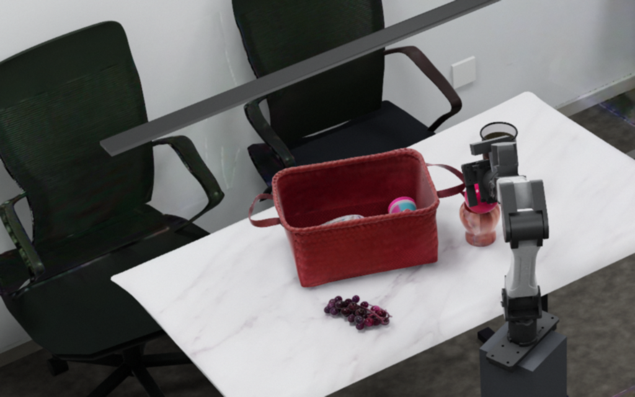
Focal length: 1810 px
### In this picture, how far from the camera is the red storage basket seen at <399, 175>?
4.39 m

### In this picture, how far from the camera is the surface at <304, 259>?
4.19 m

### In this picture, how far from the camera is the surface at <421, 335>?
4.08 m

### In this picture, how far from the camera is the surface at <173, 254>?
4.39 m

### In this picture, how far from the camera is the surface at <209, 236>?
4.44 m

